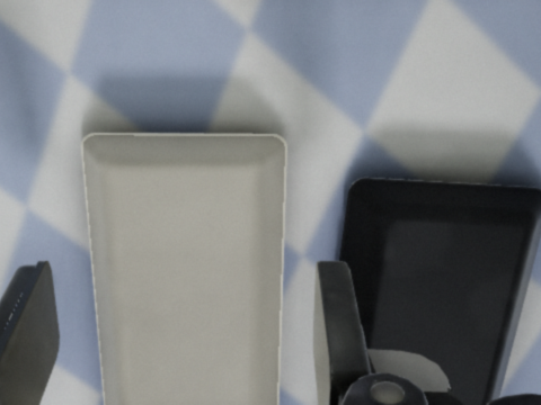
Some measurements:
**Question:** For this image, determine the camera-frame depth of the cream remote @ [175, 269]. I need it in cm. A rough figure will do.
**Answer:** 17 cm

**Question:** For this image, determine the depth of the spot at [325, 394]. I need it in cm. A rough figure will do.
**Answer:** 13 cm

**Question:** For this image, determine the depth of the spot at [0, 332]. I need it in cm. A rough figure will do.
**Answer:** 13 cm

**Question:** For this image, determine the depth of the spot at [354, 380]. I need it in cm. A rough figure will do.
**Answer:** 12 cm

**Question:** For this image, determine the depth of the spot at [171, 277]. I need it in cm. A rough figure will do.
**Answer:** 17 cm

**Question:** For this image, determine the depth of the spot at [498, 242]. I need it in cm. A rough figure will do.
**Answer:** 17 cm

